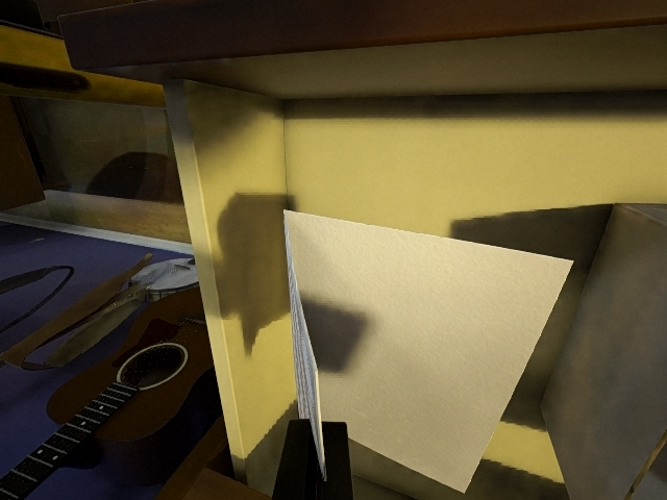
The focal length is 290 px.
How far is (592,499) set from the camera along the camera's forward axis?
0.435 ft

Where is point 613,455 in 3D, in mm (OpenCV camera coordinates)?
(117, 86, 122)

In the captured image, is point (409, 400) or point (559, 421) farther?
point (559, 421)

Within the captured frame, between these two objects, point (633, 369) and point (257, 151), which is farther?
point (257, 151)

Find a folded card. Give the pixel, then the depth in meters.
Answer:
[456,345], 0.074 meters

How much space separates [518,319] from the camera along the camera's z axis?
65mm

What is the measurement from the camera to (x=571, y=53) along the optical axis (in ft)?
0.244

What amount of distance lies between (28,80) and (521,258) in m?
0.430

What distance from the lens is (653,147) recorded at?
0.447 feet

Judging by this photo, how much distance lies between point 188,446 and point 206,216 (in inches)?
23.68

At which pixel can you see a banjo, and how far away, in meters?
(161, 275), 1.073 meters

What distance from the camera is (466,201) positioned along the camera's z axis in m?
0.172

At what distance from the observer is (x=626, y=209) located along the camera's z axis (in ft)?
0.453

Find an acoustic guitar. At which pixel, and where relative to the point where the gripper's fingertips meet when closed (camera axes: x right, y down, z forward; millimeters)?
(9, 283), offset (-1128, 68, 954)

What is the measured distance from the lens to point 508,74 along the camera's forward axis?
0.101 m

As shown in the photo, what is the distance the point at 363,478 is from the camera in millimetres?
297

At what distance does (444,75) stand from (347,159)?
88mm

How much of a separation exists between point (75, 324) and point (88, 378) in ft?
1.014

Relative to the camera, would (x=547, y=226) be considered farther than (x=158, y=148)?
No

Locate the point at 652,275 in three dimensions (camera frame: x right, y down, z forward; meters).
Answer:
(0.126, 0.010, 0.116)
